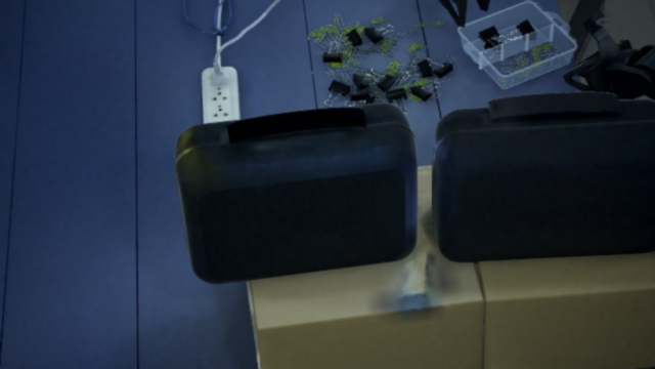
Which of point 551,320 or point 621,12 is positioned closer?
point 551,320

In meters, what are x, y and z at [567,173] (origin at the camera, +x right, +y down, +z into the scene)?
(0.310, -0.014, 2.122)

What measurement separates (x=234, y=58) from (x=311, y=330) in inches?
30.01

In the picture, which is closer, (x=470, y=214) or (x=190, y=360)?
(x=470, y=214)

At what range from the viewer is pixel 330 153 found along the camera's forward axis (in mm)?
2121

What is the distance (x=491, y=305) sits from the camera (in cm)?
220.0

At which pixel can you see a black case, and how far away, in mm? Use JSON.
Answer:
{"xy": [243, 177], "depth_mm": 2104}

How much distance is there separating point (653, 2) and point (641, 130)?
2.01m

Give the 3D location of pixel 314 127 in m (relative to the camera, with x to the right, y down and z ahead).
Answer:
(-0.017, -0.074, 2.136)

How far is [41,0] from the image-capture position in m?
2.95

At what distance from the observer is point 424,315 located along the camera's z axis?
2.20m

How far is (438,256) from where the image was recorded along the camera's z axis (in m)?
2.26

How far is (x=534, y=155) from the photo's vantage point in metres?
2.12

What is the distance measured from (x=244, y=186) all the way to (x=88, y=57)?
813 millimetres

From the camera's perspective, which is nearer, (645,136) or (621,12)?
(645,136)

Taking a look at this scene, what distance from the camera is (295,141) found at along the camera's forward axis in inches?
84.05

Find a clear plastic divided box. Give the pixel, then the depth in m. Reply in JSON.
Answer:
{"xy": [508, 22], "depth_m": 2.844}

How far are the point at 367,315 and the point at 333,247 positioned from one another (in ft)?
0.34

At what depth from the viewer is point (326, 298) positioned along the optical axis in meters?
2.21
